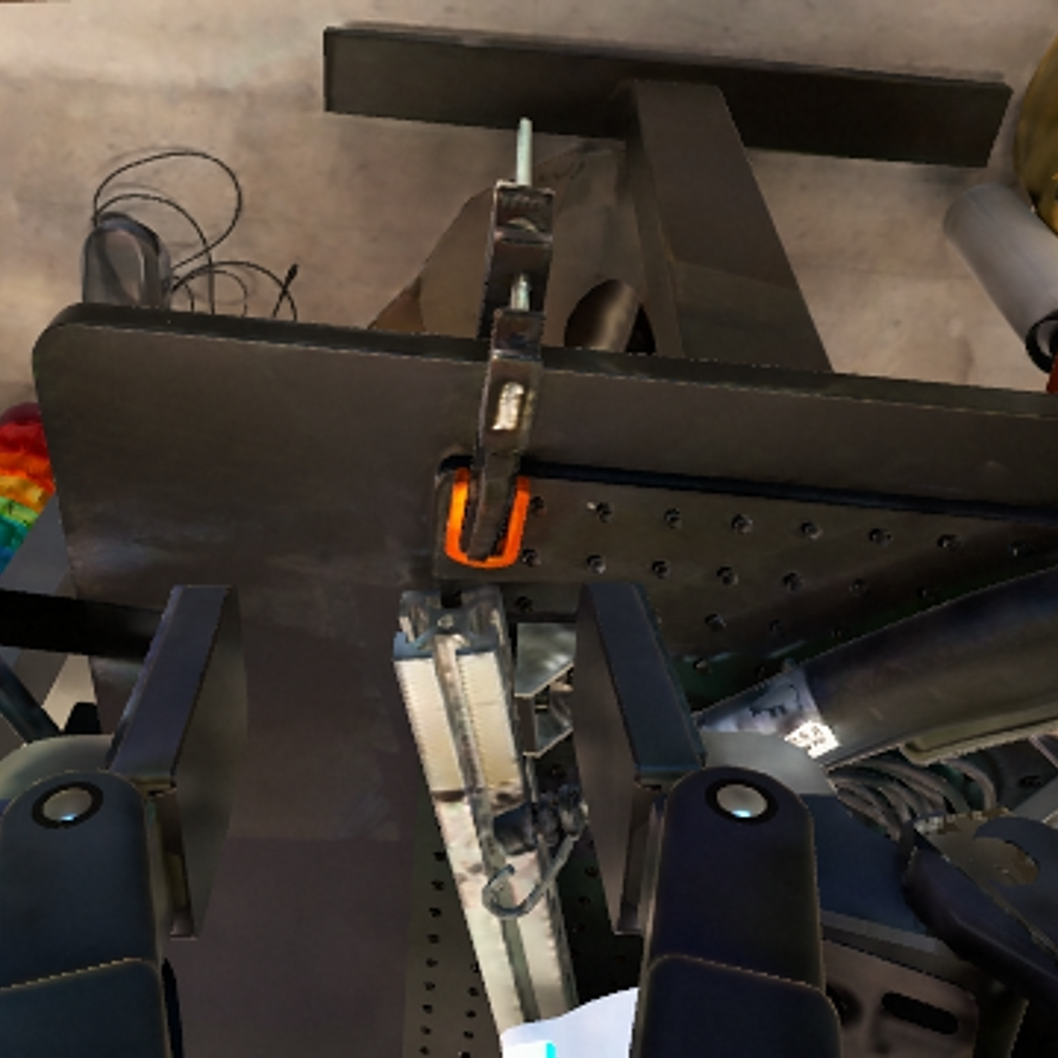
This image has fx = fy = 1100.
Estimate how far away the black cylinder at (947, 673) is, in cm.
41.2
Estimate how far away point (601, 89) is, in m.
0.99
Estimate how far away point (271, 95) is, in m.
1.05
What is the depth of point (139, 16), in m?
1.02
